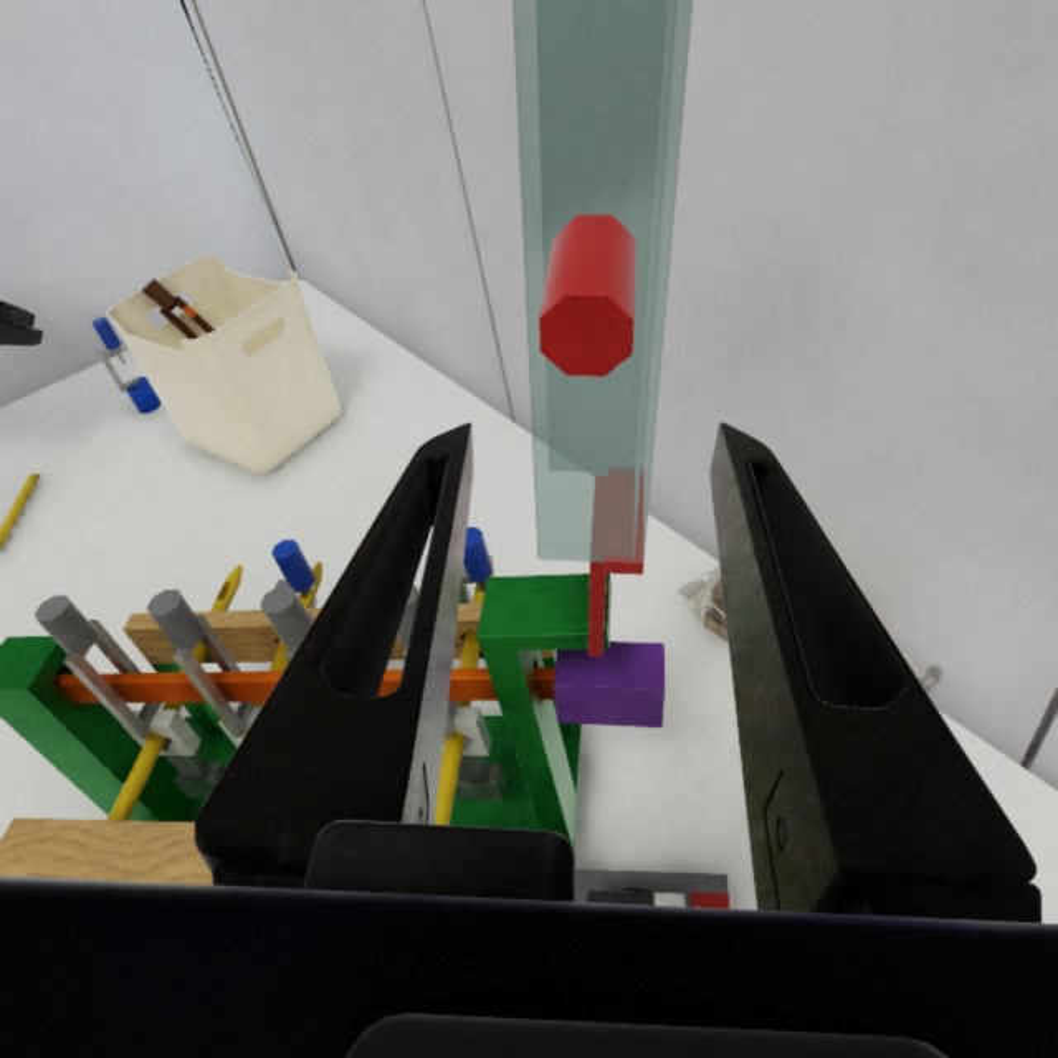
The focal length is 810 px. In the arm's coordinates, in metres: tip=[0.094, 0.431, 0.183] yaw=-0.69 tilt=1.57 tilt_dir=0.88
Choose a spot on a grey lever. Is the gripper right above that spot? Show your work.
Grey lever: pixel (185, 625)
Where the gripper would land: (669, 991)
Offset right in the picture ≈ -0.158 m
Offset up in the picture ≈ 0.078 m
Picture right, in the arm's axes = (cos(yaw), sin(yaw)) = (cos(-0.69), sin(-0.69)) = (0.771, -0.637)
Picture up, in the arm's axes = (-sin(yaw), cos(yaw)) = (0.637, 0.771)
Move = offset right * picture right + offset up * picture up = -0.158 * (0.771, -0.637) + 0.078 * (0.637, 0.771) = (-0.072, 0.161) m
Target = tip + move = (0.094, 0.431) + (-0.072, 0.161) = (0.022, 0.592) m
Distance to move = sqrt((-0.072)^2 + 0.161^2) = 0.176 m
Lined up (within 0.02 m)? 0.176 >= 0.02, so no
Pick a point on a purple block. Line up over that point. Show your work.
Purple block: pixel (632, 695)
Where the gripper would land: (669, 991)
Offset right in the picture ≈ -0.003 m
Offset up in the picture ≈ 0.063 m
Picture right, in the arm's axes = (cos(yaw), sin(yaw)) = (cos(-0.69), sin(-0.69)) = (0.771, -0.637)
Picture up, in the arm's axes = (-sin(yaw), cos(yaw)) = (0.637, 0.771)
Move = offset right * picture right + offset up * picture up = -0.003 * (0.771, -0.637) + 0.063 * (0.637, 0.771) = (0.038, 0.050) m
Target = tip + move = (0.094, 0.431) + (0.038, 0.050) = (0.132, 0.481) m
Distance to move = sqrt(0.038^2 + 0.050^2) = 0.063 m
Lined up to begin with (within 0.02 m)? 0.063 >= 0.02, so no
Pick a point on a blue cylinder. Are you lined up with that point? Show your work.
Blue cylinder: pixel (288, 562)
Where the gripper would land: (669, 991)
Offset right in the picture ≈ -0.156 m
Offset up in the picture ≈ 0.151 m
Picture right, in the arm's axes = (cos(yaw), sin(yaw)) = (cos(-0.69), sin(-0.69)) = (0.771, -0.637)
Picture up, in the arm's axes = (-sin(yaw), cos(yaw)) = (0.637, 0.771)
Move = offset right * picture right + offset up * picture up = -0.156 * (0.771, -0.637) + 0.151 * (0.637, 0.771) = (-0.024, 0.216) m
Target = tip + move = (0.094, 0.431) + (-0.024, 0.216) = (0.070, 0.647) m
Distance to move = sqrt((-0.024)^2 + 0.216^2) = 0.217 m
Lined up (within 0.02 m)? 0.217 >= 0.02, so no
